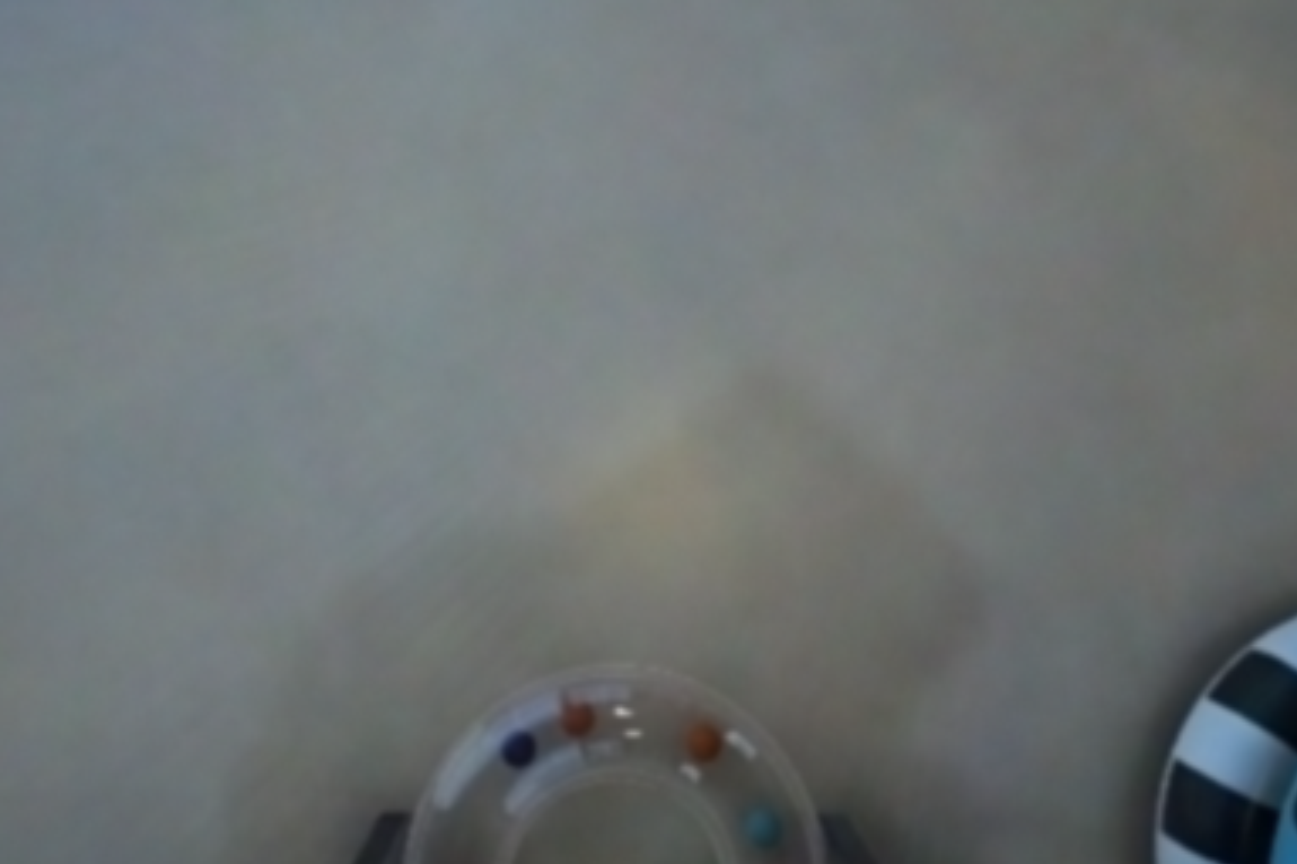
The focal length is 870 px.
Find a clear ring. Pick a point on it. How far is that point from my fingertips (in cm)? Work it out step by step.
Where the fingertips would meet: at (614, 838), depth ≈ 18.7 cm
Clear ring: at (621, 720), depth ≈ 16.4 cm
Forward = object depth − fingertip depth = 16.4 − 18.7 = -2.3 cm
Right of the fingertips ≈ 0.1 cm
Down from the fingertips ≈ -3.6 cm
Total distance = √(forward² + right² + down²) = √((-2.3)² + 0.1² + (-3.6)²) = 4.3 cm
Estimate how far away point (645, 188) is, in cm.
19.8
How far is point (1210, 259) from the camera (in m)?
0.20
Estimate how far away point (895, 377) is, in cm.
19.3
